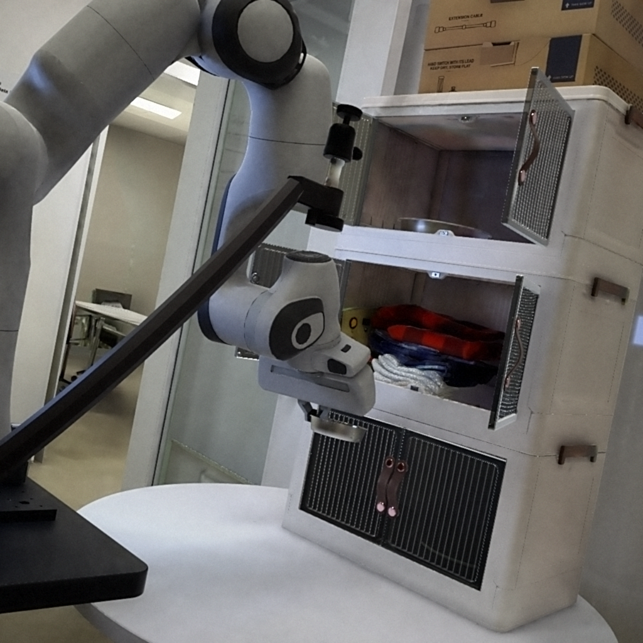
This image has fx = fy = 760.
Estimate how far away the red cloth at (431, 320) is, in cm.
142.2
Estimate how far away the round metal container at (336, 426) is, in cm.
118.8
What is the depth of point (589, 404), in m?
1.24
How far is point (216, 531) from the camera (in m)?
1.35
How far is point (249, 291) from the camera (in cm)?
108.9
